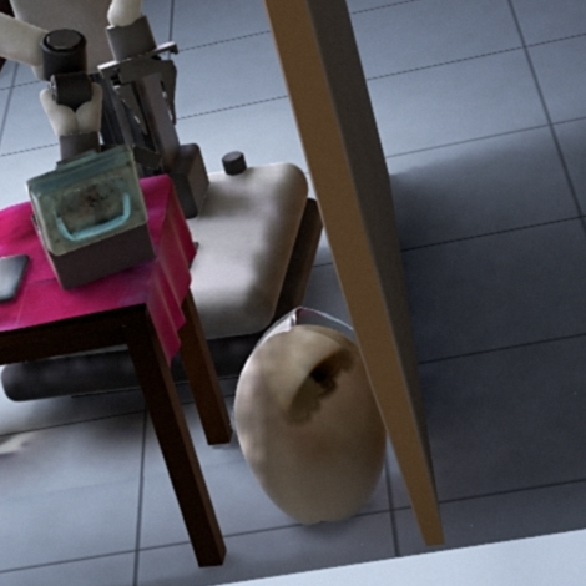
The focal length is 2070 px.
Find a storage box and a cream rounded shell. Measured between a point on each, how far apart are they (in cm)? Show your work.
Storage box: pixel (92, 223), depth ~ 278.0 cm
Cream rounded shell: pixel (317, 475), depth ~ 287.4 cm
Difference across the image ~ 46.7 cm
Depth difference = 287.4 - 278.0 = 9.4 cm
Total distance = sqrt(difference across the image**2 + depth difference**2) = sqrt(46.7**2 + 9.4**2) = 47.6 cm
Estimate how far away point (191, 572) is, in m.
2.971
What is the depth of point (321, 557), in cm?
291.6
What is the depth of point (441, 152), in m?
3.918
